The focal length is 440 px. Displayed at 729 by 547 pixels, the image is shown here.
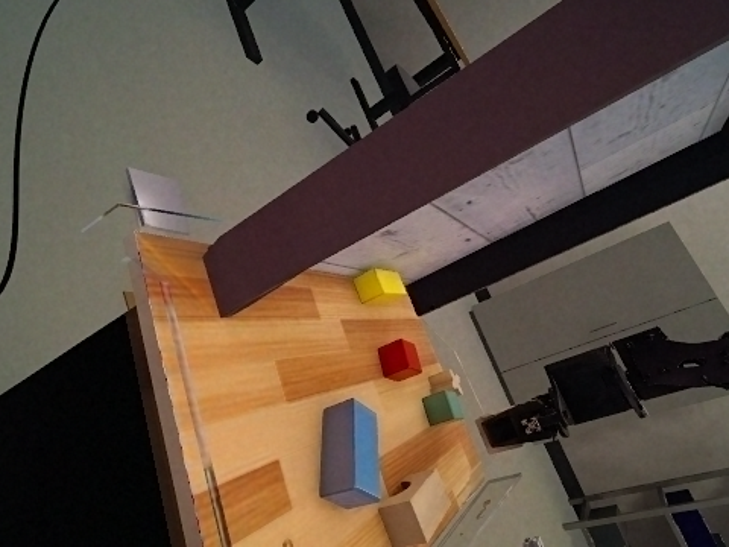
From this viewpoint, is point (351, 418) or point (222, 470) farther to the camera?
point (351, 418)

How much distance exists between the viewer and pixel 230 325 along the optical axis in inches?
10.89

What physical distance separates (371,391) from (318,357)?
0.07 metres

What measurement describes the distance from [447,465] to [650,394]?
0.674ft

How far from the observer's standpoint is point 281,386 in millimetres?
292

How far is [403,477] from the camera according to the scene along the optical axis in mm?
369

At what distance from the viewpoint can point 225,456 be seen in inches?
9.07

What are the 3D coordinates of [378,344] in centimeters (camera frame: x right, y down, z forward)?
(1.3, 7.1, 44.2)

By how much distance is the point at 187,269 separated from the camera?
26.7cm

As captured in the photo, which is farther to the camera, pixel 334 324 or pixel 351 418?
pixel 334 324

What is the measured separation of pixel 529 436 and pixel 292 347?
190mm

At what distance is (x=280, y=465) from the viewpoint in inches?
10.25

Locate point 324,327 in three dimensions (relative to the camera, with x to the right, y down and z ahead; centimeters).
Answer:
(-3.5, 4.6, 37.0)

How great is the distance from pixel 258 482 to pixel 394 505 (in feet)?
0.39

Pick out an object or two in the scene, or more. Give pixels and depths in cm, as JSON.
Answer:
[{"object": "blue rectangular block", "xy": [359, 432], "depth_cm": 29.3}, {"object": "red cube", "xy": [400, 369], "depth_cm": 41.0}, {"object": "green cube", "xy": [439, 414], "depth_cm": 45.1}, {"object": "natural wood arch block", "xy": [407, 506], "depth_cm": 31.0}, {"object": "yellow rectangular block", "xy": [380, 284], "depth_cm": 44.0}]

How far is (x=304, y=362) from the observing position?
1.068 ft

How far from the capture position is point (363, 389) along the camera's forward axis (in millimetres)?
379

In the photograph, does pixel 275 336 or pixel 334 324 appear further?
pixel 334 324
